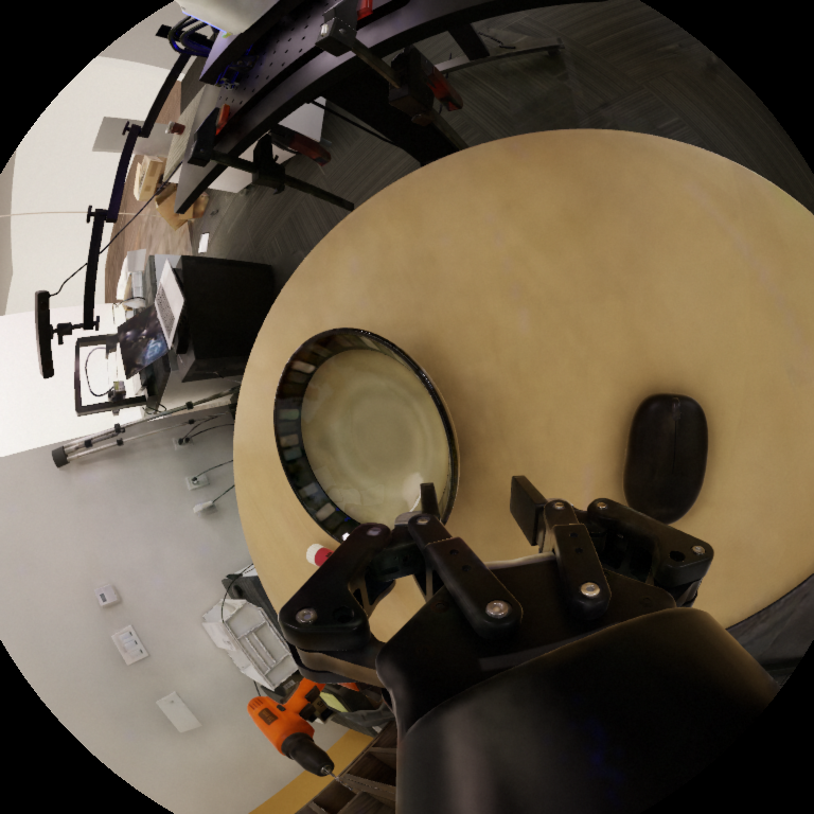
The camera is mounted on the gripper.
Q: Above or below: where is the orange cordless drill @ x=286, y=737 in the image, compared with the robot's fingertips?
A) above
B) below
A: B
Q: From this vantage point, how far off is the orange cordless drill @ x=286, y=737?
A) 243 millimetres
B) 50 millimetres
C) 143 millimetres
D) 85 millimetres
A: A
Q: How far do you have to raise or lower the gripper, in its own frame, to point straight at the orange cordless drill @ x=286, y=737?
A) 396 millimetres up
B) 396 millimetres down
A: B
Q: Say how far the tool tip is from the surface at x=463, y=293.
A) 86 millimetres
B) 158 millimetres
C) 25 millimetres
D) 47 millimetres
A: B
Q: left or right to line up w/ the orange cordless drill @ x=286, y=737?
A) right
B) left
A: B
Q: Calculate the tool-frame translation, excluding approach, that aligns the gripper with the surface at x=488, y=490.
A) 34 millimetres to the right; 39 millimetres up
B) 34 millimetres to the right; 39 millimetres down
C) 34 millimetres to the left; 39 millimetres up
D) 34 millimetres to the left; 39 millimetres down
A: B
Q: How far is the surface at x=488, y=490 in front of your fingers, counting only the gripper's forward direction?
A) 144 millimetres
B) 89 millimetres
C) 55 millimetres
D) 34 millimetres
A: B
